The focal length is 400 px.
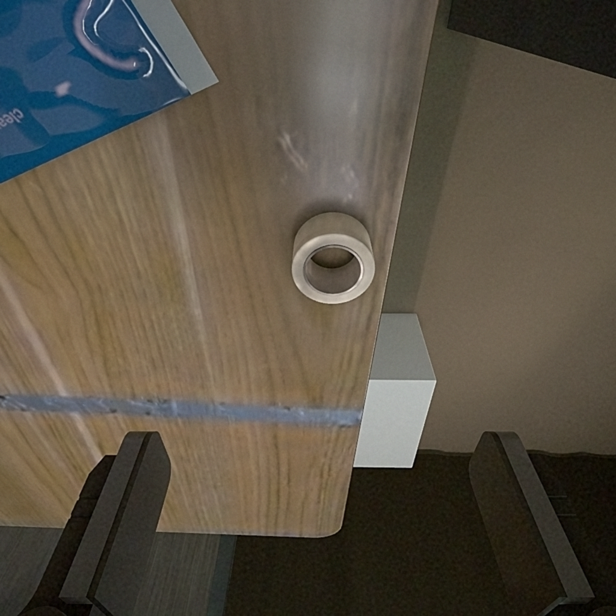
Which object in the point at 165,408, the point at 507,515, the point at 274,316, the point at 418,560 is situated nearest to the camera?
the point at 507,515

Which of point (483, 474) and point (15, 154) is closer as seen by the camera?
point (483, 474)

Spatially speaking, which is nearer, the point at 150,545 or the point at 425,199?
the point at 150,545

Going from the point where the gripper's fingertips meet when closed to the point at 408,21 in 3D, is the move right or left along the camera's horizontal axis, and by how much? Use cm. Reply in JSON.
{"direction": "right", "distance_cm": 3.4}

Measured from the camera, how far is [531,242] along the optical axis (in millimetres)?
1171

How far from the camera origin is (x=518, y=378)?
154.0 centimetres

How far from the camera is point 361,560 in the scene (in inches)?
58.11

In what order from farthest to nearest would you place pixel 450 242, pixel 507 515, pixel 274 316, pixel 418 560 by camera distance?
pixel 418 560 > pixel 450 242 > pixel 274 316 > pixel 507 515

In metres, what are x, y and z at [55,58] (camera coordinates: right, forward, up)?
(-0.097, 0.153, 0.096)

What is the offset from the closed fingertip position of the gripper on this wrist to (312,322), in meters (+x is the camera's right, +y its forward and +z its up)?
(-0.001, 0.127, 0.026)

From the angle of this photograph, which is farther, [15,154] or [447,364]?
[447,364]

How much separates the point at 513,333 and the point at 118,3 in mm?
1494

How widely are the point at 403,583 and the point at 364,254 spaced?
164.5cm

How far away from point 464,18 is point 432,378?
835mm

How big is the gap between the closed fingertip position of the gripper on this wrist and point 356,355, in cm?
14.7

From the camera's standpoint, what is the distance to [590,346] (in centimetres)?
142.5

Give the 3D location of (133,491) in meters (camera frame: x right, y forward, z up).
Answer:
(-0.039, 0.089, -0.041)

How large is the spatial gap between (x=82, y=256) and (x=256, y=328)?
0.103m

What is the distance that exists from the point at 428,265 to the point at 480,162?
1.070ft

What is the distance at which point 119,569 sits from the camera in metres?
0.083

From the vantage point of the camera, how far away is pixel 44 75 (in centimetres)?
15.7

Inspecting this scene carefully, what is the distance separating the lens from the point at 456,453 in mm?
1871

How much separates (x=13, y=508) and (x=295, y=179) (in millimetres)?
453

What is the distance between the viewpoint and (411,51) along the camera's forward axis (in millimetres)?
153

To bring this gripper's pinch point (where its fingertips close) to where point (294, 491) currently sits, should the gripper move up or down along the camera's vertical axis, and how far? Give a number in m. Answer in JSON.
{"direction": "down", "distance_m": 0.136}

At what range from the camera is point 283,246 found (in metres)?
0.209

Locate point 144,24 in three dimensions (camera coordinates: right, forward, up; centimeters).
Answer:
(-6.1, 14.8, 10.6)
